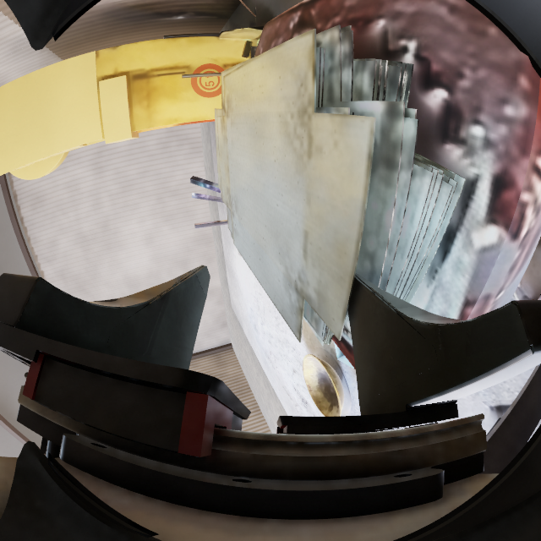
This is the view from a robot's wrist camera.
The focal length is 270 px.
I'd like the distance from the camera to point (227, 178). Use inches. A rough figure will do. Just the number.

12

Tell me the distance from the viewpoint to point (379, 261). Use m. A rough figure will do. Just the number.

0.13

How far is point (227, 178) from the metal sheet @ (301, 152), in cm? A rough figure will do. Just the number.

18

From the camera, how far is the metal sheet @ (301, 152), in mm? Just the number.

139

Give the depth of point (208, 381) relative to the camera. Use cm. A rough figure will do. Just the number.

3

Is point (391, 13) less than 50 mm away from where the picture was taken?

no

